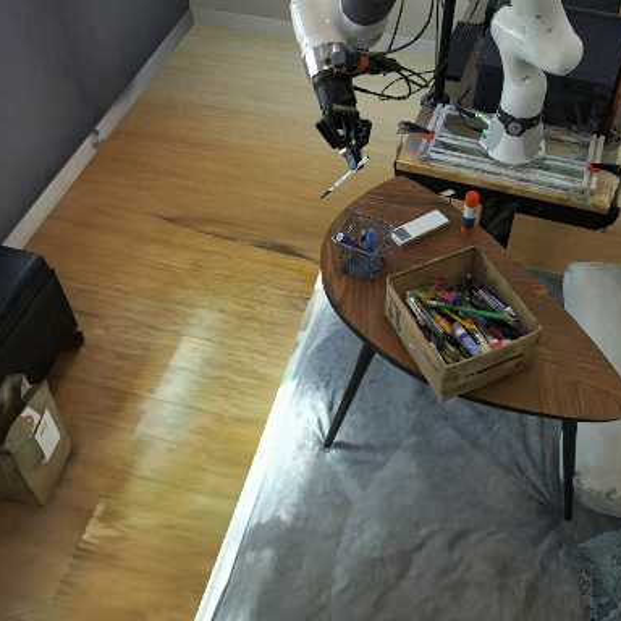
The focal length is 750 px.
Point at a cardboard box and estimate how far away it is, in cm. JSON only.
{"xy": [408, 329], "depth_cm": 135.4}
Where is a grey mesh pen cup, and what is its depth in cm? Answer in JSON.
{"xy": [353, 270], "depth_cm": 154.7}
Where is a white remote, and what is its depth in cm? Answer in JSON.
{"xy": [411, 227], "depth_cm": 161.2}
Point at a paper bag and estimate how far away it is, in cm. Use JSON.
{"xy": [21, 468], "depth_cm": 205.3}
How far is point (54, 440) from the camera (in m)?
2.15
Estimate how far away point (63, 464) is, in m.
2.33
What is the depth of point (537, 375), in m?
1.38
